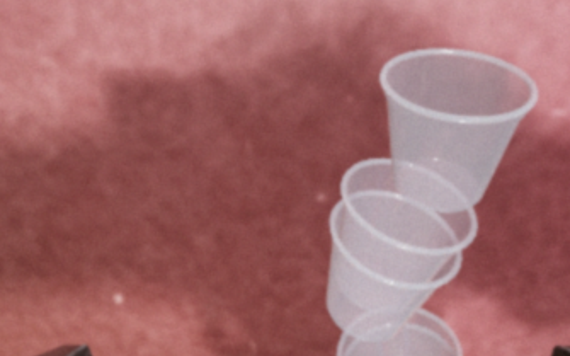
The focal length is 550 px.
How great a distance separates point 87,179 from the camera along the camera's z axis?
191mm

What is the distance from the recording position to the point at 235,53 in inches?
6.65

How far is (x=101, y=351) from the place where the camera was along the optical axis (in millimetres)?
225

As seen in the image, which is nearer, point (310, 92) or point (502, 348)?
point (310, 92)

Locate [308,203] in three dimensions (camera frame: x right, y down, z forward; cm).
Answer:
(0.8, 0.9, 19.0)

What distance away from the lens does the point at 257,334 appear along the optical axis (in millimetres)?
216

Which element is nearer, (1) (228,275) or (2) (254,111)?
(2) (254,111)

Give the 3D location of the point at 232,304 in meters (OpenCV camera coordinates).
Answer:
(-0.020, 0.047, 0.211)

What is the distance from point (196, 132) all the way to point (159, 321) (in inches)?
3.17

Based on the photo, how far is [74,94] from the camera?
17.8cm

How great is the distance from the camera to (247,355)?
0.22 metres

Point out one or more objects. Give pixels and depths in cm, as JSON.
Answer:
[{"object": "clear cup", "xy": [467, 143], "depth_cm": 13.9}]

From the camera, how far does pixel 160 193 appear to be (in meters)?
0.19

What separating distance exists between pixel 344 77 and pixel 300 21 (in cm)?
2.2

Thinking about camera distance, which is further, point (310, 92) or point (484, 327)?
point (484, 327)

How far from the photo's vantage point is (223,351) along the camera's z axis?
0.725 ft

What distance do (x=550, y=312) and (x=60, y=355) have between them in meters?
0.18

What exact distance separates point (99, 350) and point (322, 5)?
0.16 m
